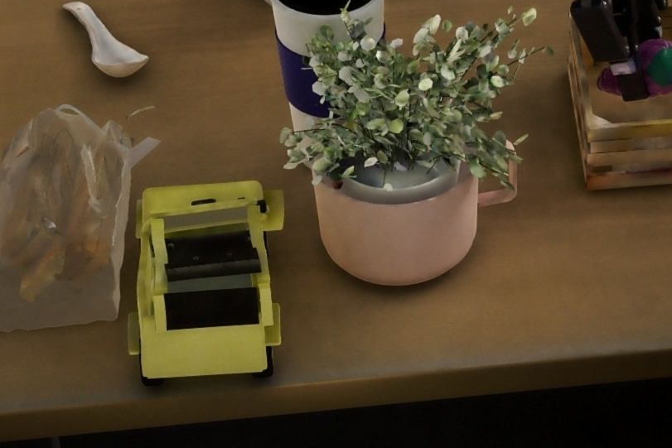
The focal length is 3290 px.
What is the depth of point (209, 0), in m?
2.798
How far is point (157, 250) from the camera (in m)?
2.366
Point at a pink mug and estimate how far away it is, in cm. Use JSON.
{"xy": [412, 250], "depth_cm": 245.3}
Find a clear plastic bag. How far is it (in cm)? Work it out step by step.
Location: (63, 185)
Endpoints: (36, 329), (89, 118)
Apparent size = √((89 − 36)² + (329 − 118)²) = 218 px
Real size ≈ 17.1 cm
Depth = focal length × real size / apparent size = 3290 × 17.1 / 218 = 258.1 cm
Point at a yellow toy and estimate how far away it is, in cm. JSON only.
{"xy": [185, 331], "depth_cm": 235.7}
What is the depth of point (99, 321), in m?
2.469
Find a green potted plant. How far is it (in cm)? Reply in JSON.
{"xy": [379, 170], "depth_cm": 246.0}
